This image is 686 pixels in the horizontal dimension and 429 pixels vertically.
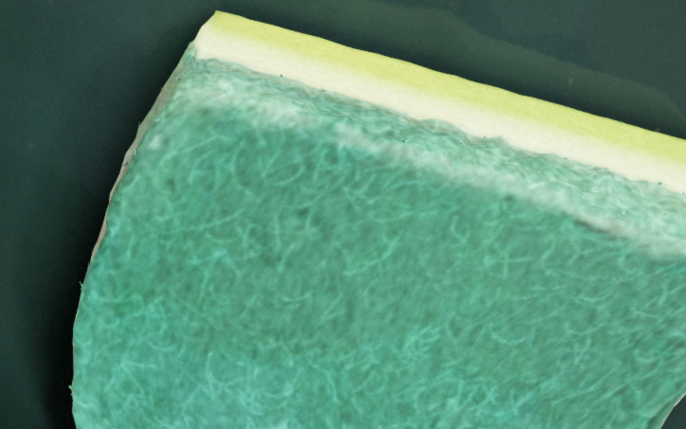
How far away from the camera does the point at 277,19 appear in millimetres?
130

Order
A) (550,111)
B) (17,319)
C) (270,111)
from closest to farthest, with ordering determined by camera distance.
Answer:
1. (270,111)
2. (550,111)
3. (17,319)

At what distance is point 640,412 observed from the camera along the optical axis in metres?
0.113

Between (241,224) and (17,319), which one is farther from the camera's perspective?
(17,319)

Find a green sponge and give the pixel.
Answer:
(383, 365)

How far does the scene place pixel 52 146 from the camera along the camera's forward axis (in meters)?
0.137

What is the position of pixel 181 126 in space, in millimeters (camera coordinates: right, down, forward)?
(-16, -8, 101)

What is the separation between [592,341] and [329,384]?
1.12 inches

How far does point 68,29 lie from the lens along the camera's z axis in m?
0.131

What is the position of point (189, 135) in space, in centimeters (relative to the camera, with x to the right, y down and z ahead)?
(-1.5, -0.8, 10.1)

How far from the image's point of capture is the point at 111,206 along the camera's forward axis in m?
0.106

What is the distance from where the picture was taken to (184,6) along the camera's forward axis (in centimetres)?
13.0

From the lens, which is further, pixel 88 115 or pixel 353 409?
pixel 88 115

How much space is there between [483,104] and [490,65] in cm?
1.3

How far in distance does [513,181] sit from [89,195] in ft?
0.209

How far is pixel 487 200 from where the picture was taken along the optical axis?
0.334ft

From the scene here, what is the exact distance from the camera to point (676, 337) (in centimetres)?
10.9

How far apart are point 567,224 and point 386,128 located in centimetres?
2.1
